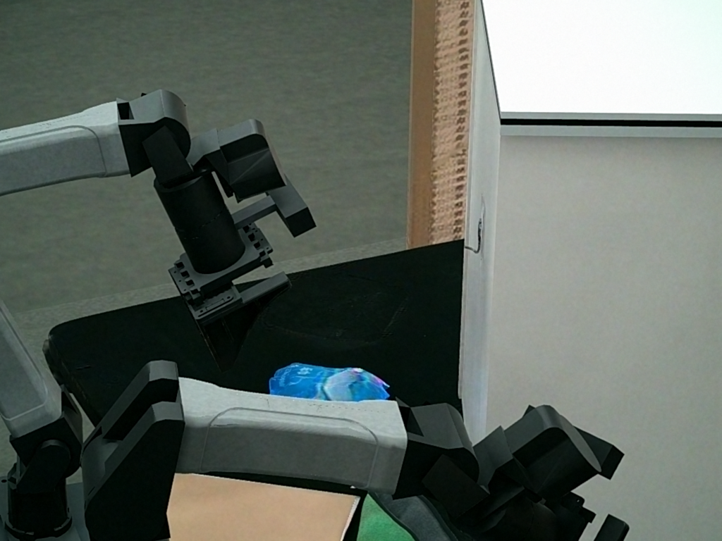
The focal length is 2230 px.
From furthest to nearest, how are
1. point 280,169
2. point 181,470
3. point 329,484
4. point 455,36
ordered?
point 455,36
point 329,484
point 280,169
point 181,470

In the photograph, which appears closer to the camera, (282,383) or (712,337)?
(712,337)

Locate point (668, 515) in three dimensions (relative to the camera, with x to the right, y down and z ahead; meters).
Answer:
(0.297, 0.236, 2.149)

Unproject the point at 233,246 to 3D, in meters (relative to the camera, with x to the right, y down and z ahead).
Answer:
(-0.127, -0.024, 2.210)

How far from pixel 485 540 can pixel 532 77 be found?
17.47 inches

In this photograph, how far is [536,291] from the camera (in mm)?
2032

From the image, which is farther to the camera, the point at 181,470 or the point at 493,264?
the point at 493,264

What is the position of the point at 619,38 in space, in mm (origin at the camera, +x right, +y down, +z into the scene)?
(243, -218, 2093)

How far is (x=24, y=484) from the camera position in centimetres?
228.1

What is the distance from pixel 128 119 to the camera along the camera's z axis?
217.3cm

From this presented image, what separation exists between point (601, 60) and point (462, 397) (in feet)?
1.886

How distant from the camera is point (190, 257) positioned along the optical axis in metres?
2.216

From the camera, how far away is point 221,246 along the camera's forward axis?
220.1cm

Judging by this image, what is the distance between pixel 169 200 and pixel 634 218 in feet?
1.525

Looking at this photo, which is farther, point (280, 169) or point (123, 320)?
point (123, 320)

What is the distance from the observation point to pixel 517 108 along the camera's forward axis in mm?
1946

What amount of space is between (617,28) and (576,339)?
0.303m

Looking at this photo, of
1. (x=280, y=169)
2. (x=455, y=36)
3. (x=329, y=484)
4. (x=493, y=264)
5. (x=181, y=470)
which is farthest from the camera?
(x=455, y=36)

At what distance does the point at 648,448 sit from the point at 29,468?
2.073ft

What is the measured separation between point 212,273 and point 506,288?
0.336 meters

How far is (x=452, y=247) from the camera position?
2932mm

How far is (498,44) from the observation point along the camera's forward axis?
81.79 inches

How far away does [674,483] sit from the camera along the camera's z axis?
2132 mm
